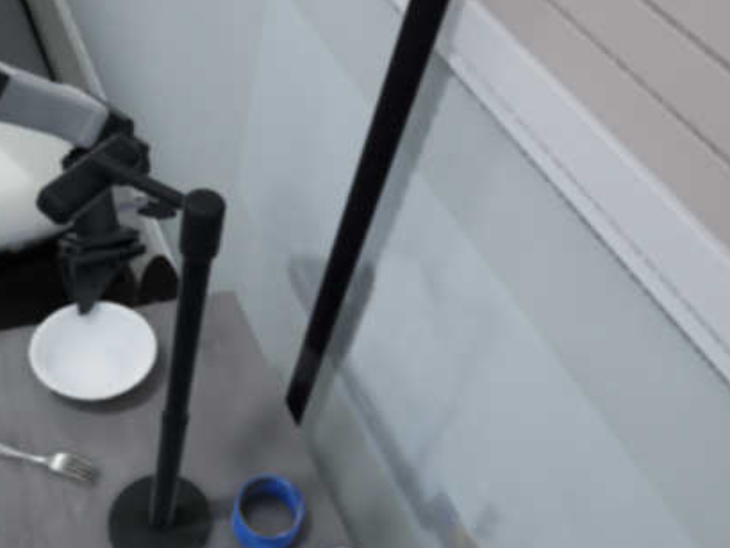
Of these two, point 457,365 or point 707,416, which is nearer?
point 707,416

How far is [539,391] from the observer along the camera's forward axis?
780 millimetres

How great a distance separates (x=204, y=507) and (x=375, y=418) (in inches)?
12.50

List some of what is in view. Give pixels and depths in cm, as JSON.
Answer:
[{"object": "silver fork", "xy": [56, 464], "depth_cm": 86.6}, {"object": "white dish", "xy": [86, 370], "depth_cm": 97.4}]

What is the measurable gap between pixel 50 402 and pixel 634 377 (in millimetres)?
695

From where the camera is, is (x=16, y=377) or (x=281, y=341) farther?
(x=281, y=341)

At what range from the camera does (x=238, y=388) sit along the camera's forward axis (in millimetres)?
1020

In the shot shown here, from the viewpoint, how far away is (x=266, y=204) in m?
1.346

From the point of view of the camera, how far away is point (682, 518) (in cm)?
64.8

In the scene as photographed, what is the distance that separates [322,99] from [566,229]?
50.4 cm

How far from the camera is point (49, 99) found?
0.807m

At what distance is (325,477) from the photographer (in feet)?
4.360

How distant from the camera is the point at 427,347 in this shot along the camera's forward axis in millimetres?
955

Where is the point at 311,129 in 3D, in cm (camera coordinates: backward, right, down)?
(-113.5, -8.2, -22.1)

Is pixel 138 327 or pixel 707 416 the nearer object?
pixel 707 416

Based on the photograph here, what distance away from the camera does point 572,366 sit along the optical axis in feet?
2.402

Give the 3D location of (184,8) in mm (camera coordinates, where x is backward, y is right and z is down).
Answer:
(-1554, -379, -560)

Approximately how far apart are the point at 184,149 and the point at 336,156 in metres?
0.766
